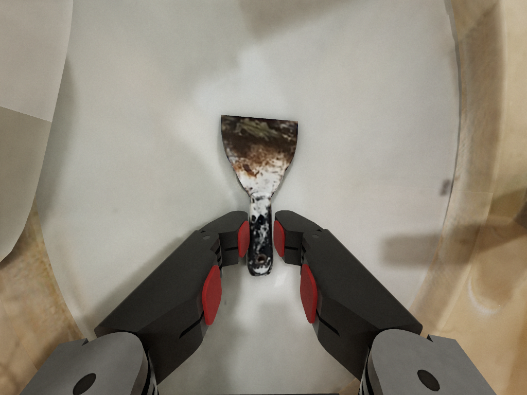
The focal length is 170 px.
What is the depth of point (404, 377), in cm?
6.2
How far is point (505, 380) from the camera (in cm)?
14.6
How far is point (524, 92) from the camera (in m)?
0.118
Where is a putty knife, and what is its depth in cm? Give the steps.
Pixel: (247, 143)
Edge pixels: (247, 268), (260, 118)
Size in pixels = √((260 − 247)² + (268 − 118)²) = 151 px
Physical size ≈ 18.7 cm
Depth = focal length × physical size / size in pixels = 170 × 18.7 / 151 = 21.1 cm
